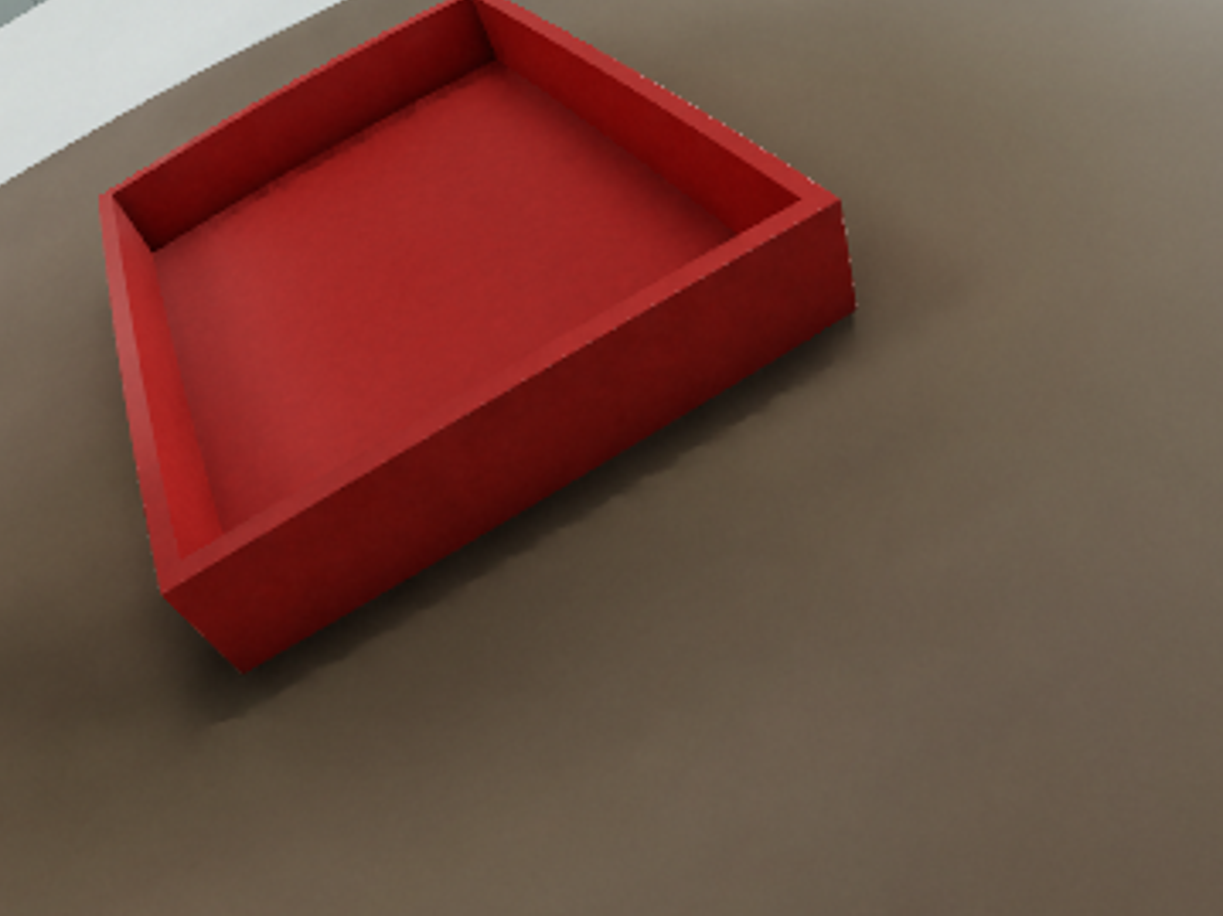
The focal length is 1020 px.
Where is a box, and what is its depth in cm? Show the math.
Pixel: (281, 393)
Endpoints: (134, 455), (711, 116)
Apparent span = √((711 - 134)² + (455 - 116)²) = 669 px
Actual span ≈ 21.6 cm
Depth = focal length × actual span / apparent span = 1020 × 21.6 / 669 = 32.9 cm
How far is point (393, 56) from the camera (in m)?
0.471
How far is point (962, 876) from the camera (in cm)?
18.5
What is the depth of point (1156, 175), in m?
0.295
